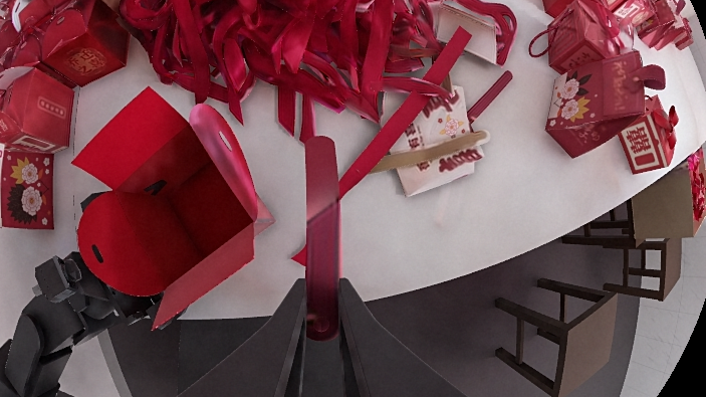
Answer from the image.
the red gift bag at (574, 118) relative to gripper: Right by 12.3 in, up by 2.0 in and forward by 6.7 in.
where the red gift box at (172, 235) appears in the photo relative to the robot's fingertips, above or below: Above.
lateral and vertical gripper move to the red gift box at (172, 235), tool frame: Left by 5.7 in and down by 2.6 in.
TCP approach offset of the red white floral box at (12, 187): 4.0 in.
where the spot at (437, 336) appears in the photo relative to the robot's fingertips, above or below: Below.
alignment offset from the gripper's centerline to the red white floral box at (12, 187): Left by 15.9 in and down by 0.6 in.
